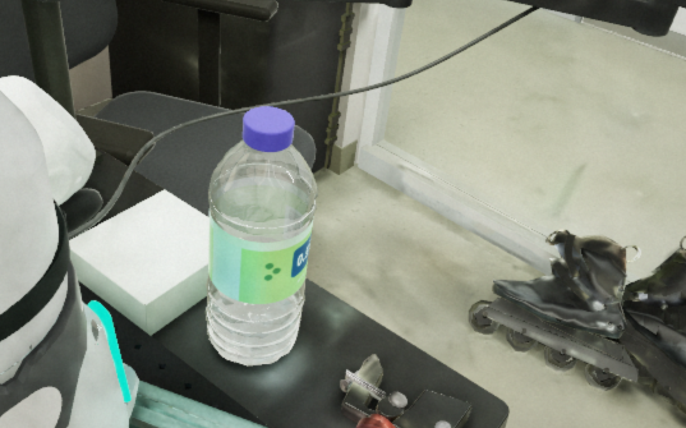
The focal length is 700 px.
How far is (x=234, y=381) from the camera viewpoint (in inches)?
19.50

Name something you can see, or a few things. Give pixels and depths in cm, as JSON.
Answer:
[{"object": "water bottle", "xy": [258, 293], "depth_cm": 44.7}, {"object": "clamp", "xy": [442, 413], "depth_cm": 47.2}]

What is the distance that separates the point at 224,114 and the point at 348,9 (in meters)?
1.174

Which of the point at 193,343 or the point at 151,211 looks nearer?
the point at 193,343

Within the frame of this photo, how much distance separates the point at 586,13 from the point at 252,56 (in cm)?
117.7

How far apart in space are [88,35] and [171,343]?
1.014 m

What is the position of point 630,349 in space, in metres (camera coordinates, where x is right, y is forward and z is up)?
(0.660, 1.624, -0.311)

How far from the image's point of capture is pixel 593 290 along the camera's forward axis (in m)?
1.625

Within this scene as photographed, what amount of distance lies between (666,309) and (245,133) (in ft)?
4.754

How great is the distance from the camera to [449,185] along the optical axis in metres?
1.991

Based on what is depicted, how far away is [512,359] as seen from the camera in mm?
1624

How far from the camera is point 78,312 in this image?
0.301 m

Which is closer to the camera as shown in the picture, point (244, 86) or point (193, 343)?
point (193, 343)

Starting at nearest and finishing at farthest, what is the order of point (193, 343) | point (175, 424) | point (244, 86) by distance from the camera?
point (175, 424)
point (193, 343)
point (244, 86)

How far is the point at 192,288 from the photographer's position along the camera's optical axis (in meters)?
0.531

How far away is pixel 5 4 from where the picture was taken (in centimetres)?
112.4

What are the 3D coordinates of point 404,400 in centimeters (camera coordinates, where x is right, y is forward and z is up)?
(4.1, 47.5, -12.6)

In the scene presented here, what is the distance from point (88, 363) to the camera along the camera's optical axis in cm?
33.7
